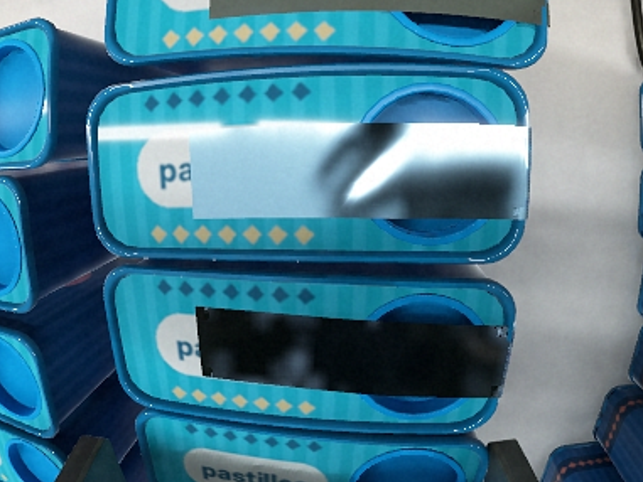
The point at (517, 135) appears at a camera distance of 6.6 cm.
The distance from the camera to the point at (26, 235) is 8.1 cm.
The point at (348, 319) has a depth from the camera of 7.6 cm.
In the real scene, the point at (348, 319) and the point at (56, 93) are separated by 7.6 cm, point to point.
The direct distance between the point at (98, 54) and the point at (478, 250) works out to 9.7 cm.
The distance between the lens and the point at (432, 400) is 8.5 cm.
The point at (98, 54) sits 8.9 cm from the camera.
